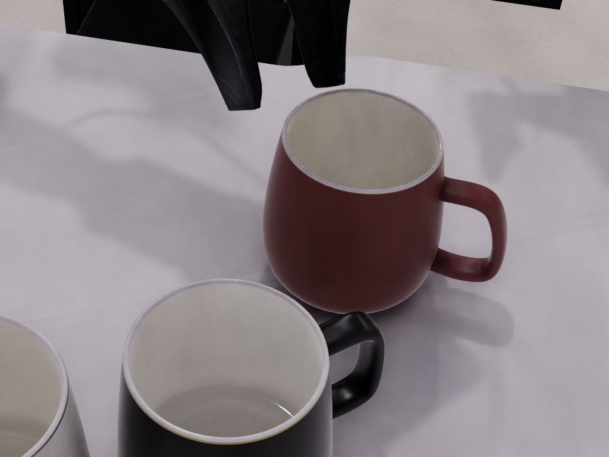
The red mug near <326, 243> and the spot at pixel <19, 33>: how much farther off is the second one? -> My estimate is 20.0cm.
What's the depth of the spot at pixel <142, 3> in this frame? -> Looks like 129.5cm.
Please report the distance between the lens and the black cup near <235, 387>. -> 51.6cm, roughly.
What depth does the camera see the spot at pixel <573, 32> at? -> About 202.3cm from the camera.
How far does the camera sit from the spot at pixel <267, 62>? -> Roughly 123.0cm.
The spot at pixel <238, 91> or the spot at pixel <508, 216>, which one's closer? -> The spot at pixel <238, 91> is the nearer one.
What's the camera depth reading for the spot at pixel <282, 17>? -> About 129.4cm from the camera.
